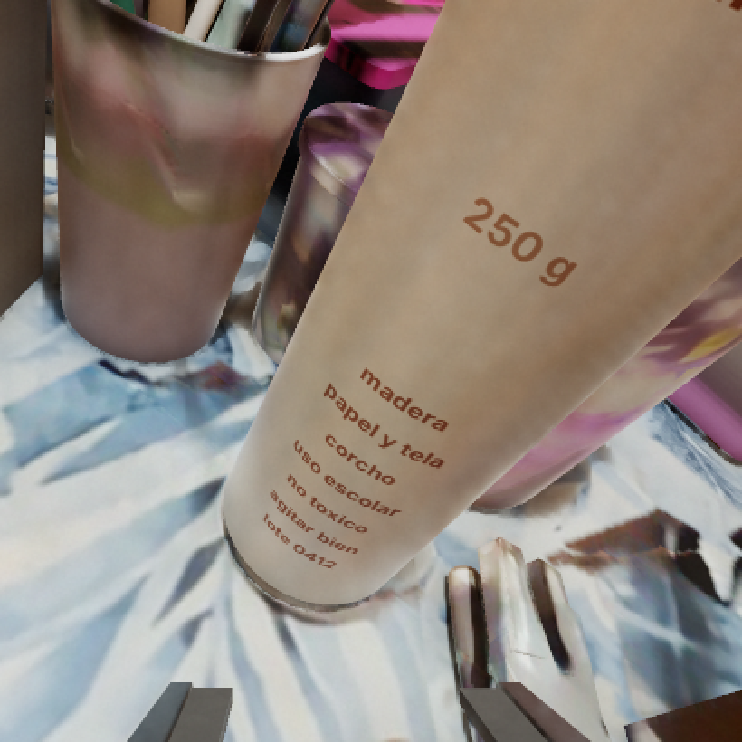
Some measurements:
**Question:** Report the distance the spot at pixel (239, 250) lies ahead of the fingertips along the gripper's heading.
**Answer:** 6.7 cm.

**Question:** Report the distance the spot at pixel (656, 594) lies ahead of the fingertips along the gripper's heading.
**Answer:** 10.9 cm.

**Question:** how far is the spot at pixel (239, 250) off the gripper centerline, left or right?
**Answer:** It comes to 2.6 cm to the left.

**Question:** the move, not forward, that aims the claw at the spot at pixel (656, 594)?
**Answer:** 12.1 cm to the right and 0.2 cm up, then it's aligned.

